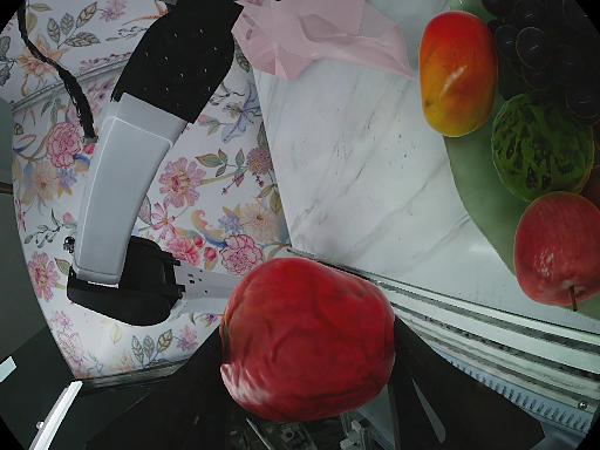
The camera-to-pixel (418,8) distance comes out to sixteen centimetres.
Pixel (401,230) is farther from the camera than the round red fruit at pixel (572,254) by twenty-four centimetres.
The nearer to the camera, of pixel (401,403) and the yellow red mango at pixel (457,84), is pixel (401,403).
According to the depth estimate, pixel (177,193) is sixty-seven centimetres from the camera.
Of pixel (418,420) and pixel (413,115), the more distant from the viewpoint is pixel (413,115).
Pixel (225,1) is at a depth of nine centimetres.
